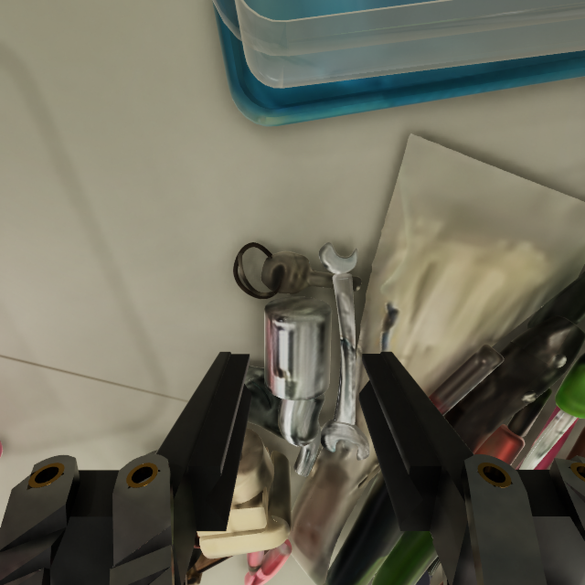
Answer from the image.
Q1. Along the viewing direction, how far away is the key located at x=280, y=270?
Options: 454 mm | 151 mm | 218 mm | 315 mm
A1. 151 mm

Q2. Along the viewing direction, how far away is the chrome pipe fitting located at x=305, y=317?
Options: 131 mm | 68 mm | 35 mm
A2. 131 mm

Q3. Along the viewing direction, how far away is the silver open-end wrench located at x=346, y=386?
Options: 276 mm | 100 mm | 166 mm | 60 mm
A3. 166 mm

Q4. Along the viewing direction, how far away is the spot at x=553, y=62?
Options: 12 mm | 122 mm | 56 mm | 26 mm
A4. 122 mm

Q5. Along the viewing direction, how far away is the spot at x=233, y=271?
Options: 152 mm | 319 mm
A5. 152 mm

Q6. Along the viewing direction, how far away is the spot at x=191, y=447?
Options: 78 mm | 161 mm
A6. 78 mm

